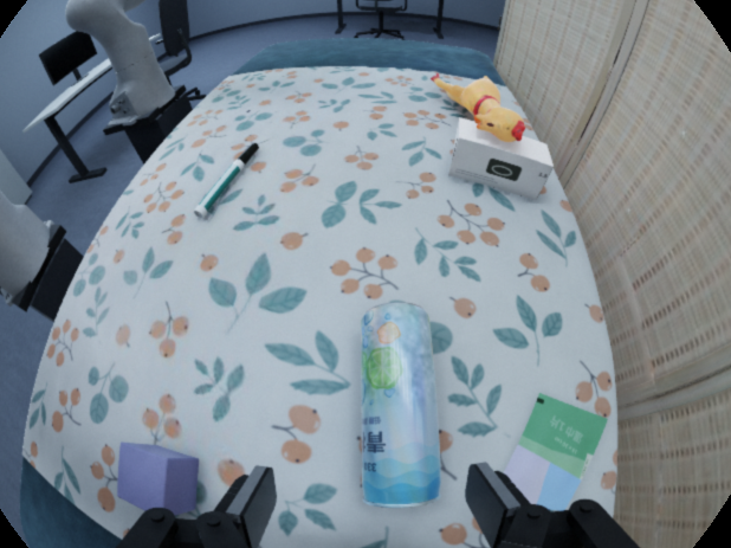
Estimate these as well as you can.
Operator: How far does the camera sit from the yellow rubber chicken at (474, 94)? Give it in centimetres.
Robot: Approx. 39.2 centimetres.
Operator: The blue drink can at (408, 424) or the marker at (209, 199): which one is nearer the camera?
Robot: The blue drink can.
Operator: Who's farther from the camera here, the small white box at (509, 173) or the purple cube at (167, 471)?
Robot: The small white box.
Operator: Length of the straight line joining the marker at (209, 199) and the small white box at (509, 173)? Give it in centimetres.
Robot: Approx. 38.5 centimetres.
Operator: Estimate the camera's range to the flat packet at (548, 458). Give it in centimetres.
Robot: Approx. 19.2 centimetres.
